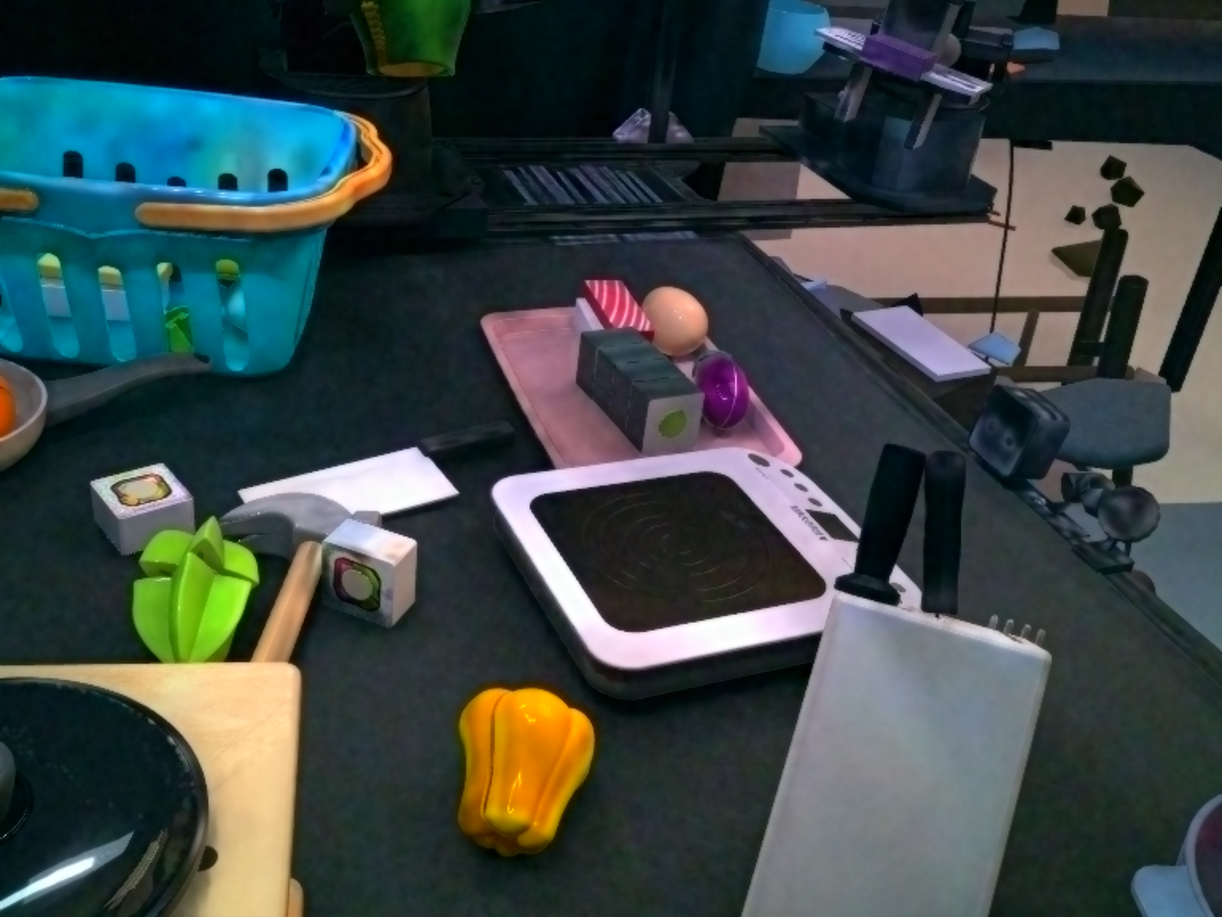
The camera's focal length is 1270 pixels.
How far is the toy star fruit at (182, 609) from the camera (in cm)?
55.9
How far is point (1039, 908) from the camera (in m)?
0.489
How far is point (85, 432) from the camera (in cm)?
69.9
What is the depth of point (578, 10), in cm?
116.4
